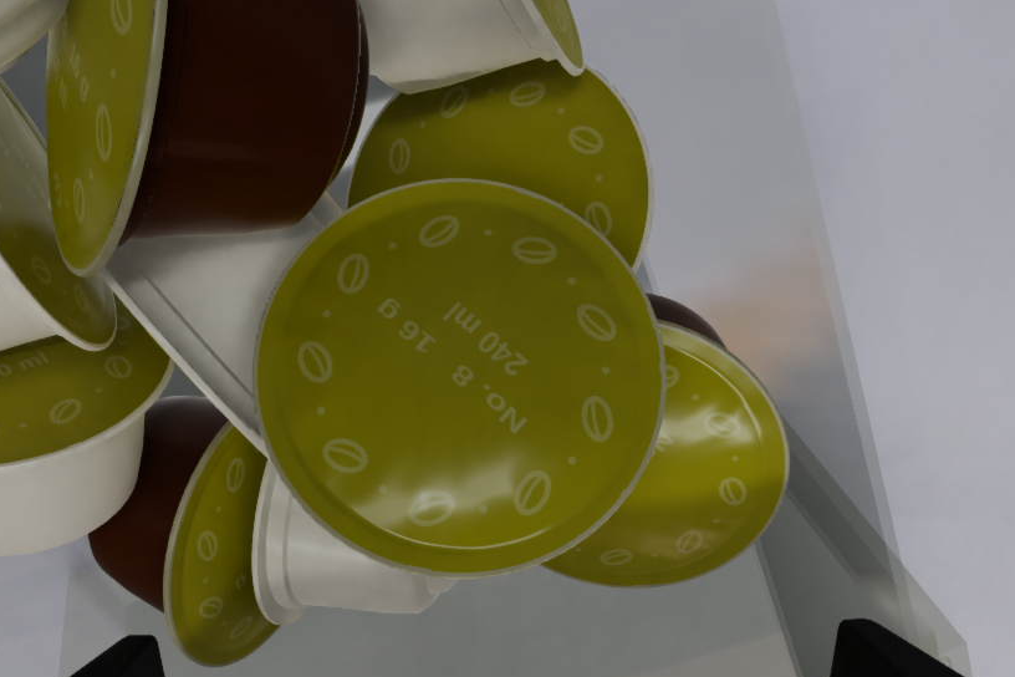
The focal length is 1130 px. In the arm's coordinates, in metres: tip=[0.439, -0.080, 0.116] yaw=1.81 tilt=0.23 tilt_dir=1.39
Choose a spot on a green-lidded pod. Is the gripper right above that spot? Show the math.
Green-lidded pod: at (417, 397)
Going straight down, the gripper lands at: (417, 432)
Error right in the image ≈ 0.001 m
Error up in the image ≈ 0.004 m
Image right, in the arm's axes = (cos(yaw), sin(yaw)) = (cos(1.81), sin(1.81)) = (-0.237, 0.972)
Image up, in the arm's axes = (-sin(yaw), cos(yaw)) = (-0.972, -0.237)
Move = error right × image right + error up × image up = 0.001 × (-0.237, 0.972) + 0.004 × (-0.972, -0.237) = (-0.004, 0.000) m
Target = tip + move = (0.439, -0.080) + (-0.004, 0.000) = (0.435, -0.080) m
Distance to move = √((-0.004)² + 0.000²) = 0.004 m
Lined up (within 0.02 m)? 0.004 < 0.02, so yes
